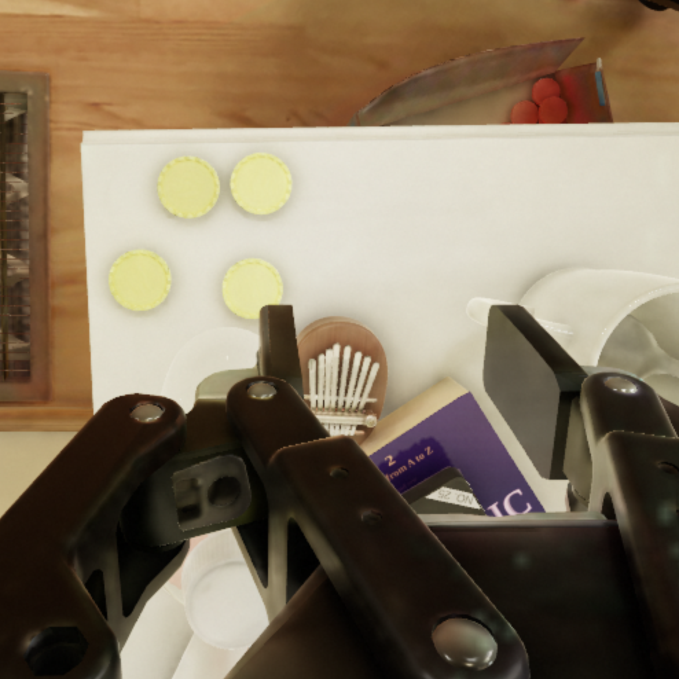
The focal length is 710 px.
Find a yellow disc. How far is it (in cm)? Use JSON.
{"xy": [134, 286], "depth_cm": 37.1}
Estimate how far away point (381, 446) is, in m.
0.368
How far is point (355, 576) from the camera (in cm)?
7.4
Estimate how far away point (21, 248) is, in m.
1.020
